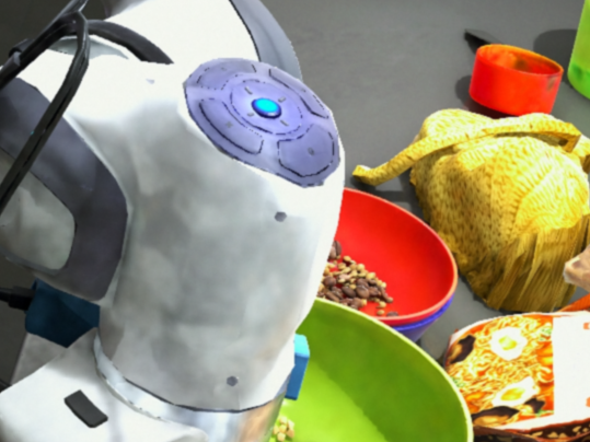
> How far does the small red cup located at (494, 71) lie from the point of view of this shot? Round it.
189 cm
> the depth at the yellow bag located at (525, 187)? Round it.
170 cm
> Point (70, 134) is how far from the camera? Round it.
112 cm
